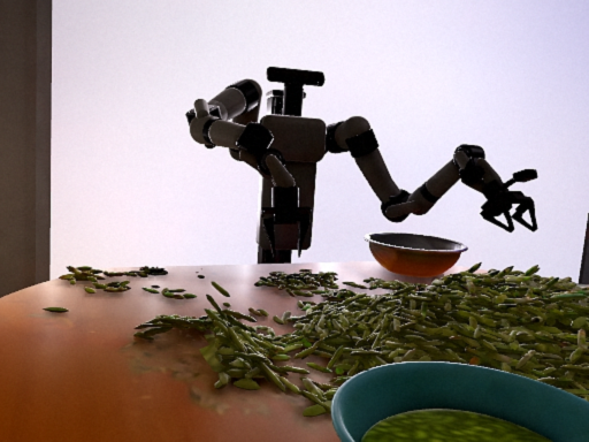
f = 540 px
### The green pods at (113, 286) from the spot at pixel (287, 426), distance?
539 millimetres

### is the green pods at (113, 286) closer than 2000 millimetres to the camera
yep

### Compared with the spot at pixel (379, 289), is the spot at pixel (52, 424) farther from the camera?
nope

### Depth to the metal bowl at (426, 260), please.
1202 millimetres

### Does the spot at pixel (29, 195) lie farther from the camera than the spot at pixel (281, 135)?
yep

### Q: distance between the spot at pixel (260, 381) and the metal bowl at (426, 260)?
660 millimetres

### Estimate how far from the lens the spot at pixel (287, 426) is.
544 millimetres

